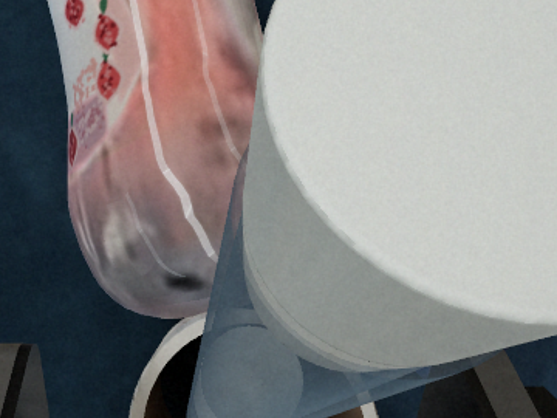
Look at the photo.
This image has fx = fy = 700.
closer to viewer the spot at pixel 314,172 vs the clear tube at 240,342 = spot at pixel 314,172
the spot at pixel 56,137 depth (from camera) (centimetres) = 22.4
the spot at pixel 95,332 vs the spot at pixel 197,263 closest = spot at pixel 197,263
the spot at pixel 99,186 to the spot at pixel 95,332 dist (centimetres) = 7.3
